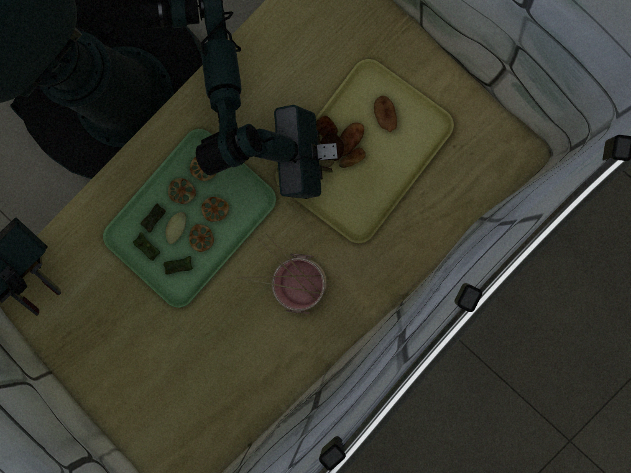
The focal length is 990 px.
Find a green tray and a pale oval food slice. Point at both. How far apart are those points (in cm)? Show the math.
Green tray: at (245, 214), depth ≈ 192.1 cm
Pale oval food slice: at (179, 227), depth ≈ 192.9 cm
Gap in the image plane ≈ 13.2 cm
Depth gap = 192.9 − 192.1 = 0.8 cm
Straight-line distance = √(gap in the image plane² + depth gap²) = √(13.2² + 0.8²) = 13.2 cm
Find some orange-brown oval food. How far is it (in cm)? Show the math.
Pixel: (380, 107)
Opposite edges: (379, 96), (391, 131)
Span in the image = √((391 − 379)² + (131 − 96)²) = 37 px
Physical span ≈ 7.0 cm
Depth = focal length × physical span / span in the image = 990 × 7.0 / 37 = 187.3 cm
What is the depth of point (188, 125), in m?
1.95
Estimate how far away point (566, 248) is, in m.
2.54
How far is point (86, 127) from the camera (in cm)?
245.0
